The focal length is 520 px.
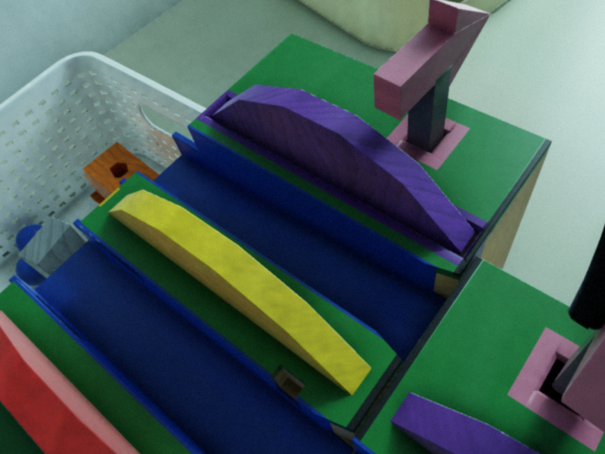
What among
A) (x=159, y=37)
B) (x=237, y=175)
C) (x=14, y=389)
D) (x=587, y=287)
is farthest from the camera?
(x=159, y=37)

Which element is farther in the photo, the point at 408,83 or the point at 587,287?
the point at 408,83

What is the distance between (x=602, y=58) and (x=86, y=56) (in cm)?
36.4

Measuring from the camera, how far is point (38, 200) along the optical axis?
0.382 m

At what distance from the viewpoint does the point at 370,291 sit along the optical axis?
0.188 metres

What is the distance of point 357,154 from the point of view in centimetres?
16.6

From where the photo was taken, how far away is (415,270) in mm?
176

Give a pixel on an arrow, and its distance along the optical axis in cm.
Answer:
[427,97], 17.1 cm

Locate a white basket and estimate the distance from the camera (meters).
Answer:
(41, 83), 0.315 meters

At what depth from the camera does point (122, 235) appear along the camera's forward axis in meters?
0.190

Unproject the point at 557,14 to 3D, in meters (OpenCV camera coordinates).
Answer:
(0.208, -0.173, 0.411)

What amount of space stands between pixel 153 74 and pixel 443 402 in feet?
1.262

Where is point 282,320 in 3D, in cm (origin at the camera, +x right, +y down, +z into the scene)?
(-0.5, 2.6, 14.2)

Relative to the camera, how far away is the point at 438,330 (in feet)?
0.508

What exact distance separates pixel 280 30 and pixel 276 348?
35.7 centimetres

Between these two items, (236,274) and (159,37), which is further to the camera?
(159,37)

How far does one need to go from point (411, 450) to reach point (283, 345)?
4.7 cm

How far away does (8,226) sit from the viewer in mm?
341

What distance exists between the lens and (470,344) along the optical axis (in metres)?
0.151
